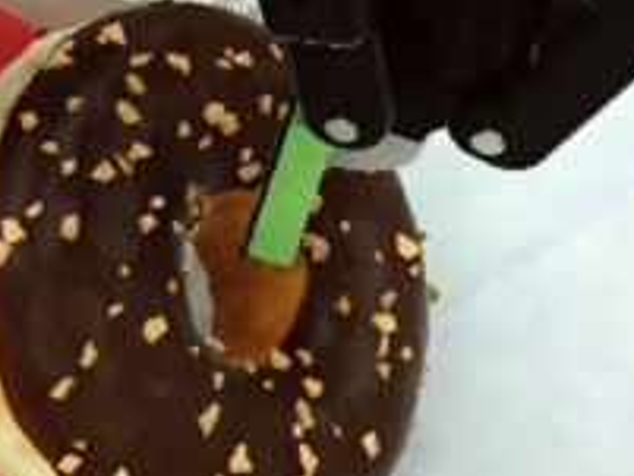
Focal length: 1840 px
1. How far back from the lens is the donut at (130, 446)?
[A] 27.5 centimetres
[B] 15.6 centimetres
[A] 27.5 centimetres
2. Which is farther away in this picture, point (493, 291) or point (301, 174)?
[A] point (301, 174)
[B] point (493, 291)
[B] point (493, 291)
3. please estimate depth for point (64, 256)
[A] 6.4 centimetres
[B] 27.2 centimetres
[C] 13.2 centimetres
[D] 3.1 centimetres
[B] 27.2 centimetres
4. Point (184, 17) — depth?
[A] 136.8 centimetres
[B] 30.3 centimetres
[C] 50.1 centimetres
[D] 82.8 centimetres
[B] 30.3 centimetres
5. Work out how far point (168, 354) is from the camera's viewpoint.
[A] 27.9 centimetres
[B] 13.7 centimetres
[A] 27.9 centimetres
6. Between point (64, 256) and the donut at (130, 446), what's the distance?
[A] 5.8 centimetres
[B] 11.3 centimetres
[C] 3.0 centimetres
[C] 3.0 centimetres
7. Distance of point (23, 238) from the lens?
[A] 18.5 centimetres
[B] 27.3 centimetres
[B] 27.3 centimetres
